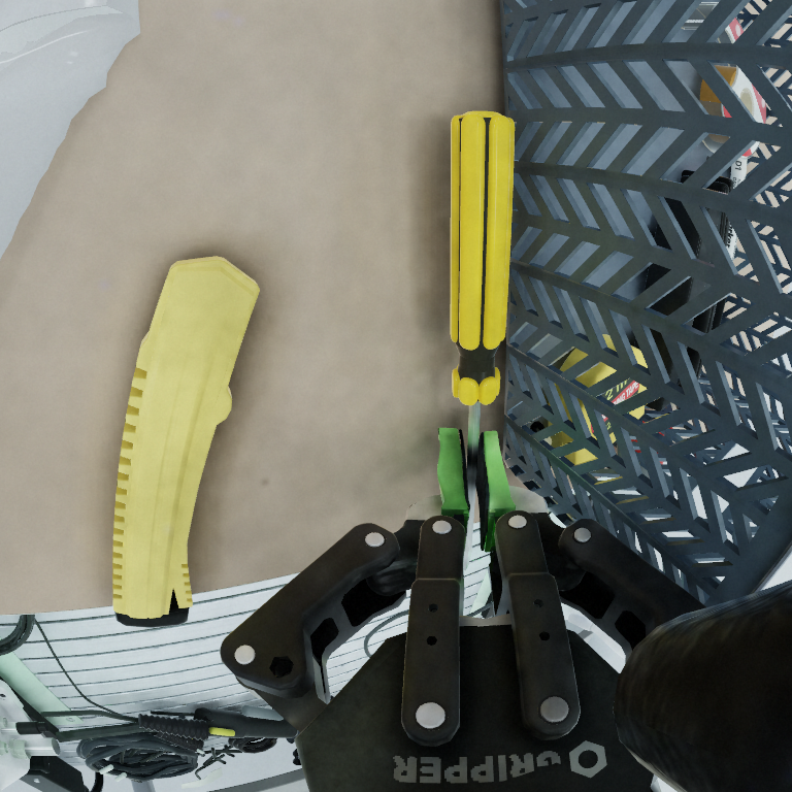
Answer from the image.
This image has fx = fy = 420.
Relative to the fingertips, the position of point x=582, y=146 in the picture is higher.
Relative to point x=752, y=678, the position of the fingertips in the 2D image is higher.
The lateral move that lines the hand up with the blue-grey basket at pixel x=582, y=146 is 4.4 cm right.
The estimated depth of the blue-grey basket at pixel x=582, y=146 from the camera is 13.9 cm.
